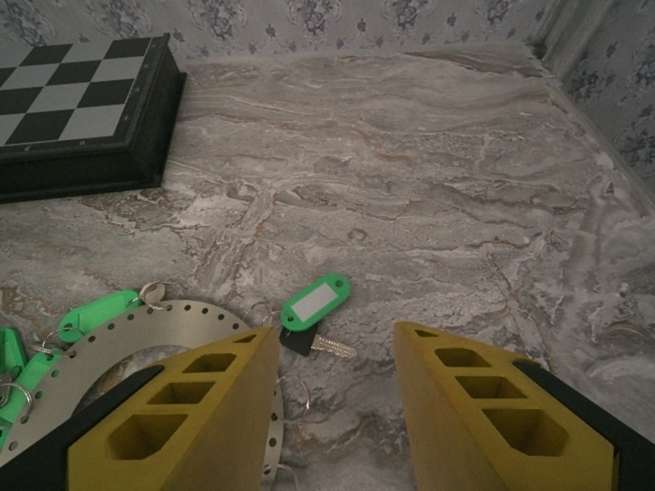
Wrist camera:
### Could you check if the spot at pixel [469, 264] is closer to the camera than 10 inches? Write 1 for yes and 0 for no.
1

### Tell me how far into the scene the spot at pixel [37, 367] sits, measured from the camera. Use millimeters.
It's 161 millimeters away.

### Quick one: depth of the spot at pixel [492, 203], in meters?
Around 0.226 meters.

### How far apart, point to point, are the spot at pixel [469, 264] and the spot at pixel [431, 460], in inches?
The distance is about 6.3 inches.

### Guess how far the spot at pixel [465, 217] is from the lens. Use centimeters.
It's roughly 21.9 centimeters from the lens.

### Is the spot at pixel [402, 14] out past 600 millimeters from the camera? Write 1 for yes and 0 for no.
0

